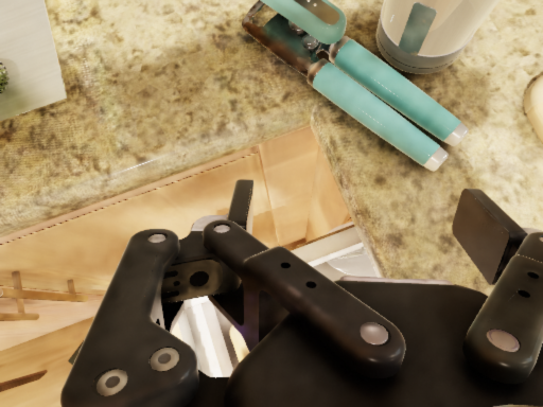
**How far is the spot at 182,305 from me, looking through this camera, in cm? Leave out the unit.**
11.9

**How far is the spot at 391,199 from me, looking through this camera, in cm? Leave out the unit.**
29.4

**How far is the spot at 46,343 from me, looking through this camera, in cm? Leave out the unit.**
110.5

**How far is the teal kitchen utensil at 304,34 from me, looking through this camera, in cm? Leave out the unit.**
32.4

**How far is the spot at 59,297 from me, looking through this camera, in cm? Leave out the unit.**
57.9

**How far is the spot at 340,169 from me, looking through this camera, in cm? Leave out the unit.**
30.9

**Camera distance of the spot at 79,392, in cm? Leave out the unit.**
6.6

